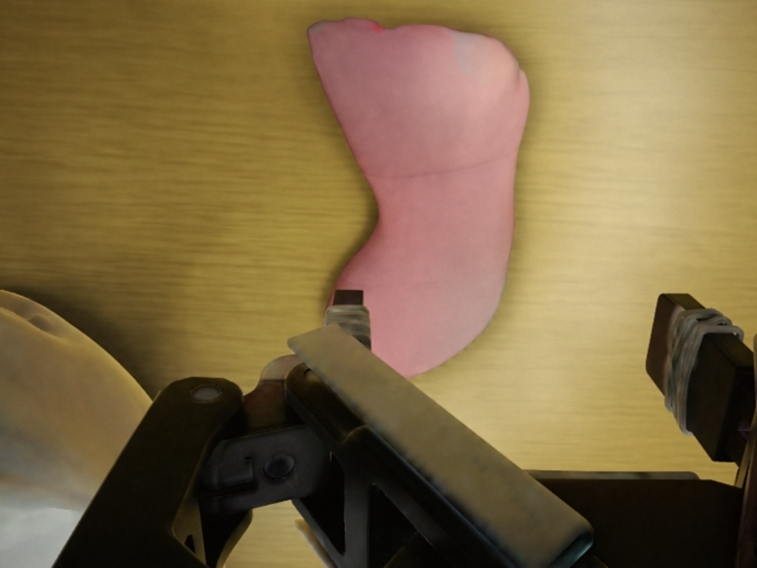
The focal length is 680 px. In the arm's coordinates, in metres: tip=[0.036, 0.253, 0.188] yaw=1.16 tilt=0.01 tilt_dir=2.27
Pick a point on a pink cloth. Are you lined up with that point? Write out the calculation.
Pink cloth: pixel (414, 131)
Where the gripper would land: (454, 209)
Offset right in the picture: about -0.018 m
Offset up in the picture: about 0.031 m
Picture right, in the arm's axes = (cos(yaw), sin(yaw)) = (cos(1.16), sin(1.16)) = (0.399, 0.917)
Picture up, in the arm's axes = (-sin(yaw), cos(yaw)) = (-0.917, 0.399)
Move = offset right * picture right + offset up * picture up = -0.018 * (0.399, 0.917) + 0.031 * (-0.917, 0.399) = (-0.036, -0.004) m
New position = tip + move = (0.036, 0.253) + (-0.036, -0.004) = (0.000, 0.249) m
Length of the move = sqrt((-0.036)^2 + (-0.004)^2) = 0.036 m
Lined up (within 0.02 m)? 0.036 >= 0.02, so no
